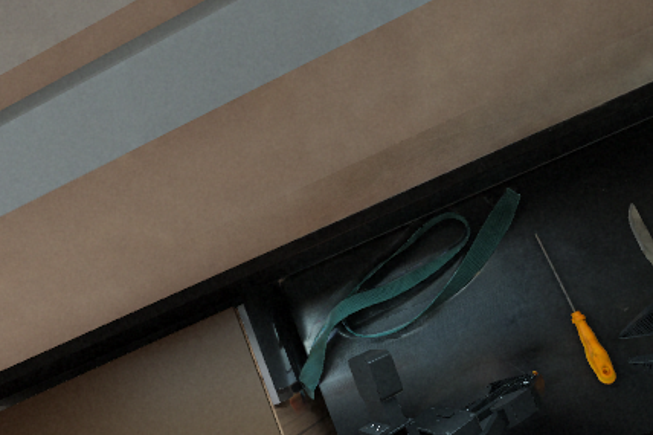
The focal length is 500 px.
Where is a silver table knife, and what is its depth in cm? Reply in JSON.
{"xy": [640, 226], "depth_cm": 69.4}
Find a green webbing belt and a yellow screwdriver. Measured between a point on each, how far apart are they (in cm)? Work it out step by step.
Green webbing belt: pixel (472, 261), depth ≈ 72.3 cm
Yellow screwdriver: pixel (607, 371), depth ≈ 67.1 cm
Difference across the image ≈ 22.6 cm
Depth difference = 72.3 - 67.1 = 5.2 cm
Straight-line distance = √(difference across the image² + depth difference²) = √(22.6² + 5.2²) = 23.2 cm
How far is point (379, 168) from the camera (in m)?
0.562
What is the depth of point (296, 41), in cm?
29.1
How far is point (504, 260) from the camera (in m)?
0.728
